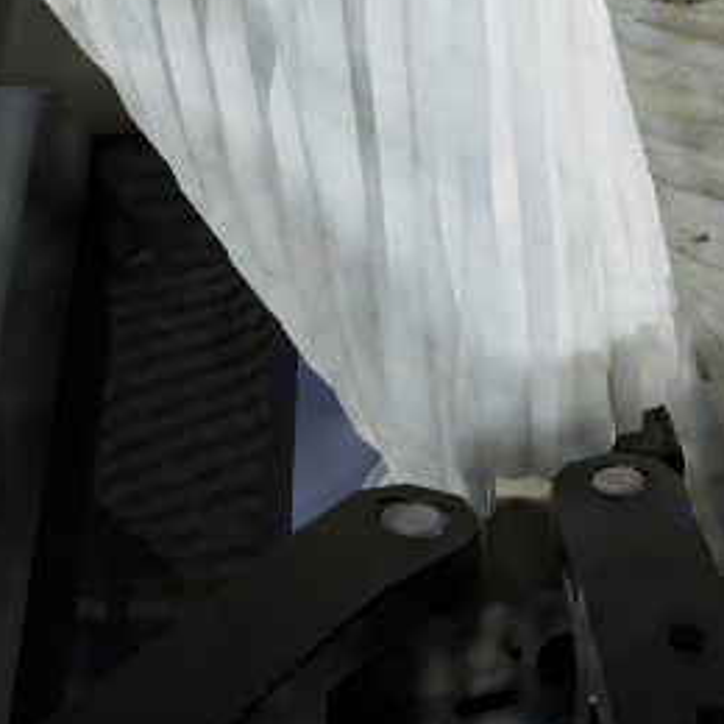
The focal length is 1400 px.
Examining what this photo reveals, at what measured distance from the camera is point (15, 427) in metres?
0.201

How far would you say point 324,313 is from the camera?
0.140 m

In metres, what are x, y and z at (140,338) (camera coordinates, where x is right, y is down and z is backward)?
(-0.037, -0.004, -0.232)

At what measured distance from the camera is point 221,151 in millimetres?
139

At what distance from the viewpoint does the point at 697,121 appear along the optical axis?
0.222m

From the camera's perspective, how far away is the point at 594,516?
11.9 cm

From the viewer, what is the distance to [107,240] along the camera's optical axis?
0.794ft

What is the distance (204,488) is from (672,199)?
0.275 ft

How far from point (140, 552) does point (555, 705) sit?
10.3cm

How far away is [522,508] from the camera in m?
0.130

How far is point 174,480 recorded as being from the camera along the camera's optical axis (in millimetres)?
218

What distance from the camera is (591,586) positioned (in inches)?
4.00

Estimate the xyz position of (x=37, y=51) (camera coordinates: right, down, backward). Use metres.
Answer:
(-0.061, -0.058, -0.262)

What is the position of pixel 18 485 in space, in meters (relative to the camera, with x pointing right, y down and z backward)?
(-0.050, 0.018, -0.203)
